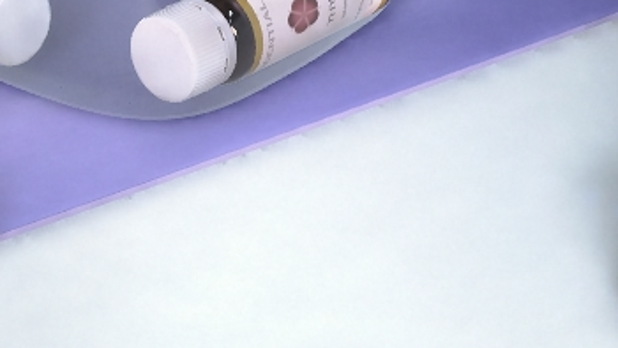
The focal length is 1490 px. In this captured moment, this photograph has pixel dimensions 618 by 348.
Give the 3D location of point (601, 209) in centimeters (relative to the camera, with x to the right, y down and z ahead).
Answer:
(6.1, 0.7, 31.7)

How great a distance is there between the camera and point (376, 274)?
291mm

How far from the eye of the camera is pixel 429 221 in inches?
12.19

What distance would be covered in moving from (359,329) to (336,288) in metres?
0.014

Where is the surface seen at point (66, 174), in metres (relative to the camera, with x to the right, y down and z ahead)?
(-0.052, 0.000, 0.317)

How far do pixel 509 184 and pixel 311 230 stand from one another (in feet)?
0.158

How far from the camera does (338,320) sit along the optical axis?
10.89 inches

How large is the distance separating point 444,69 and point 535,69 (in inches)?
0.98

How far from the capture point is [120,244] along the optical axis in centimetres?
29.7

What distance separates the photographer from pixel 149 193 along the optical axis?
0.316m

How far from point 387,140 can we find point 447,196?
1.10 inches

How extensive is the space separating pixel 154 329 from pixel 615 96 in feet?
0.483

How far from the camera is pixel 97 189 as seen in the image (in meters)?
0.311

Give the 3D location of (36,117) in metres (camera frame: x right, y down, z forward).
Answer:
(-0.063, -0.013, 0.340)

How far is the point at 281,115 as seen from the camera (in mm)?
345

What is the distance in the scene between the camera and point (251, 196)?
1.036 ft

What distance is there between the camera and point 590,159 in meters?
0.336

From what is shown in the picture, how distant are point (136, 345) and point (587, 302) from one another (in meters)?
0.086
